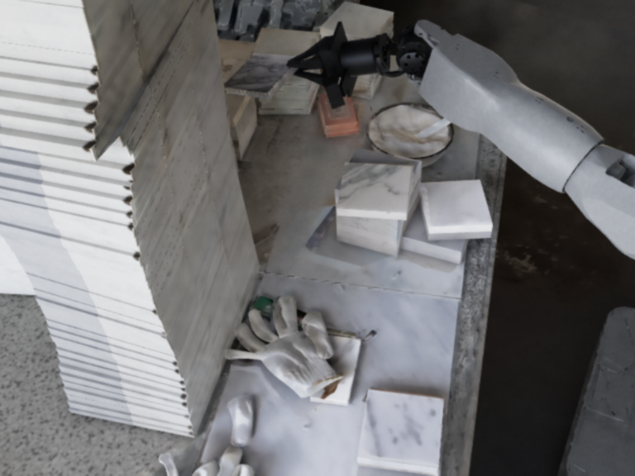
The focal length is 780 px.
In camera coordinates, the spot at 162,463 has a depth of 1003 mm.
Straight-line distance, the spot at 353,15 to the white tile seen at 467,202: 455 mm.
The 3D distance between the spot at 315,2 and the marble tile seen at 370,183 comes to 1466 mm.
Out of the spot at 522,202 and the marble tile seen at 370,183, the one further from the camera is the spot at 522,202.
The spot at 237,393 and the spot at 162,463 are 132 mm apart.
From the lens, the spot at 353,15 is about 1429 mm away.
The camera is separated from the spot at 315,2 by 2444 mm.
